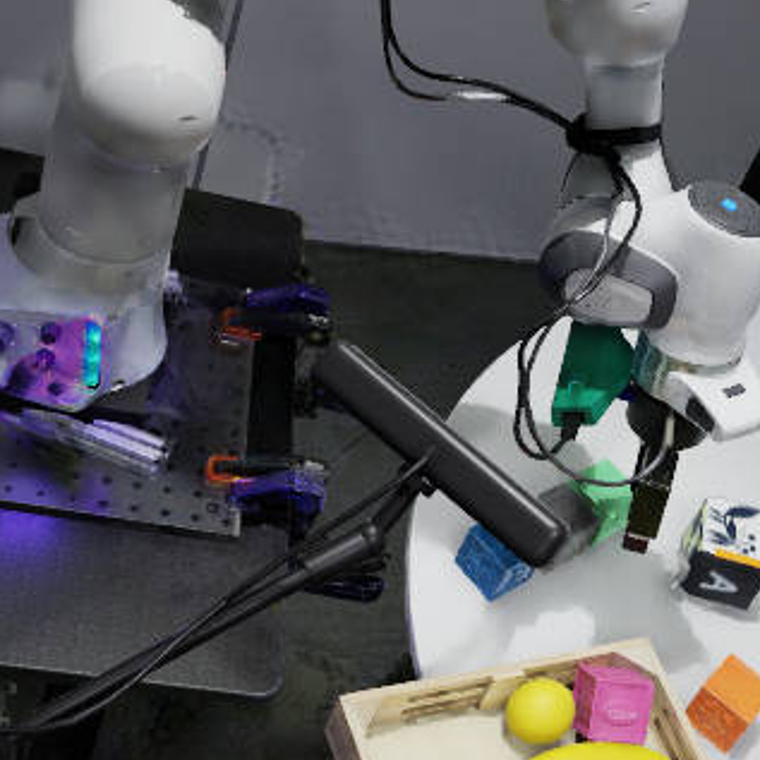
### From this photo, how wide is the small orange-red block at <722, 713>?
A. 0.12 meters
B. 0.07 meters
B. 0.07 meters

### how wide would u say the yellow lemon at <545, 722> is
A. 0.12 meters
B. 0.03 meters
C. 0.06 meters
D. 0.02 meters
C. 0.06 meters

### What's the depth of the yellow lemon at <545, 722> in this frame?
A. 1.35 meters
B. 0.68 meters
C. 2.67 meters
A. 1.35 meters

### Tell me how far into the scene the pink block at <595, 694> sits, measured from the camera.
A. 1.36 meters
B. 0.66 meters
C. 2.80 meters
A. 1.36 meters

